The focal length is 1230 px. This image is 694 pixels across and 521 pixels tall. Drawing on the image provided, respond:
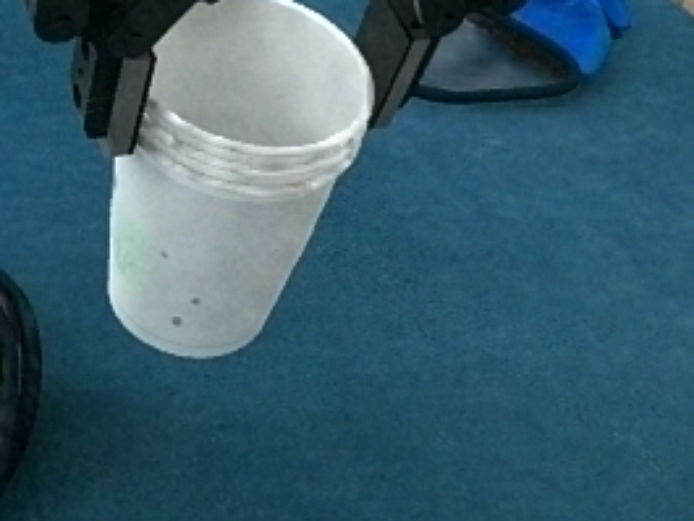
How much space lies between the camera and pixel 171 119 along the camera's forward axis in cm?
30.6

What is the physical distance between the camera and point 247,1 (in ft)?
1.158

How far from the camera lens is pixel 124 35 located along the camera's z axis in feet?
0.917

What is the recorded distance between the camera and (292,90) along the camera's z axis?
0.368 m

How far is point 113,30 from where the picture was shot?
277 millimetres

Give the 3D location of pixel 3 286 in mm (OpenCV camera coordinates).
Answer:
(-125, 9, 441)

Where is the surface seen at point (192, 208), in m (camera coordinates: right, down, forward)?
(-0.041, -0.014, 0.325)

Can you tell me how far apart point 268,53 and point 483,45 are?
0.395 meters

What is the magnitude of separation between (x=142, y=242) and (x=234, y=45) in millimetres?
66

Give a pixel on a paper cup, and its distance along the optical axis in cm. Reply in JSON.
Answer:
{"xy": [176, 270], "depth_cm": 34.5}

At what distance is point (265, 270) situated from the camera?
35.1cm

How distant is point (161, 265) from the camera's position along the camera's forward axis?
1.136 ft

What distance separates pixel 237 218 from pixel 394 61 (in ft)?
0.197

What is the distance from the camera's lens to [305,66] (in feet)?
1.186

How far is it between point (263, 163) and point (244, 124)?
0.072 meters
